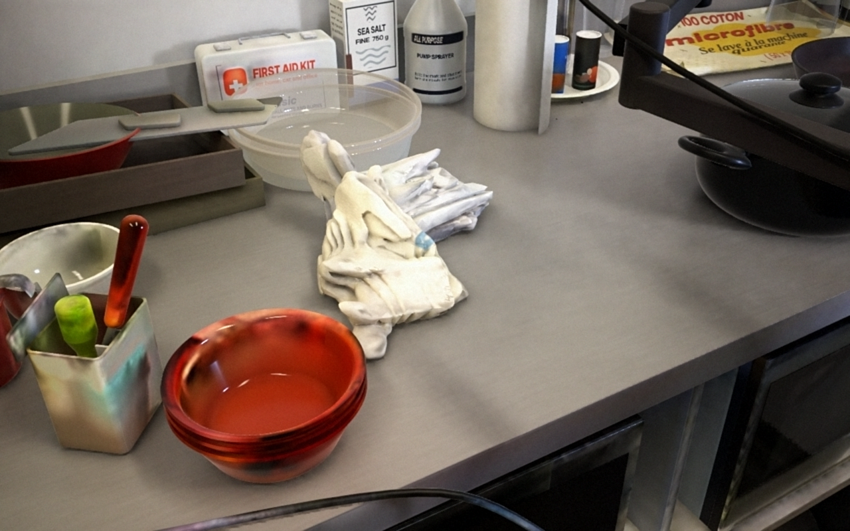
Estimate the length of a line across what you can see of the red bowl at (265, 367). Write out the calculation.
Actual size ≈ 15.6 cm
Edge pixels: (160, 394), (365, 359)
Apparent size = √((365 - 160)² + (394 - 359)²) = 208 px
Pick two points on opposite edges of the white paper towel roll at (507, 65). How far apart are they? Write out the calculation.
Actual size ≈ 11.9 cm
Edge pixels: (474, 65), (553, 67)
Apparent size = √((553 - 474)² + (67 - 65)²) = 79 px
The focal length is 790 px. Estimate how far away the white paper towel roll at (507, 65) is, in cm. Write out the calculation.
Distance from the camera = focal length · actual size / apparent size = 790 · 11.9 / 79 = 119.0 cm
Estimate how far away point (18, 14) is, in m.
1.040
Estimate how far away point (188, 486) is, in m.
0.611
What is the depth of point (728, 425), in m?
0.988
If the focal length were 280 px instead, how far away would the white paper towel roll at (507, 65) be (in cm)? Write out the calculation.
Distance from the camera = focal length · actual size / apparent size = 280 · 11.9 / 79 = 42.2 cm
